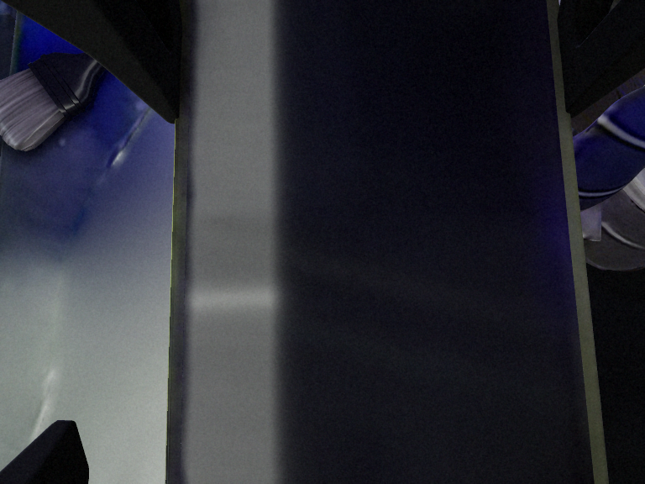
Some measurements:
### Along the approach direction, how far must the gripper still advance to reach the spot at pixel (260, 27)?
0.068 metres

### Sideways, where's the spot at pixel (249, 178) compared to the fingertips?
0.024 metres left

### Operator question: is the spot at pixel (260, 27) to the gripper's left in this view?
yep

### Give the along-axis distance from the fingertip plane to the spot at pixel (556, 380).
0.014 metres

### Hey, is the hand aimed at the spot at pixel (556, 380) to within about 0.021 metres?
nope

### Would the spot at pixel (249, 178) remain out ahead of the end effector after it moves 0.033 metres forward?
yep

